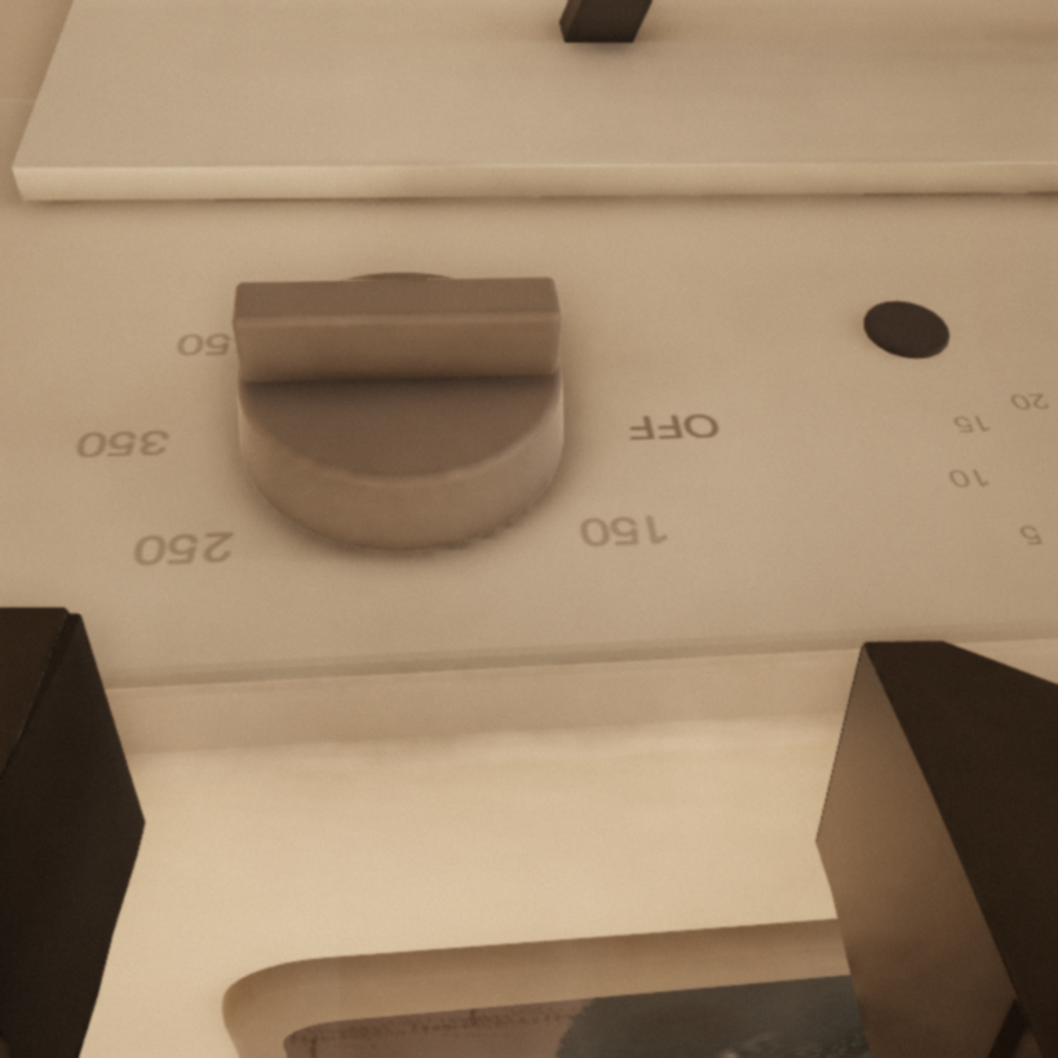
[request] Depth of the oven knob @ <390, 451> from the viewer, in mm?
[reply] 118 mm
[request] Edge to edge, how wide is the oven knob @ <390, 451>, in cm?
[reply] 3.5 cm
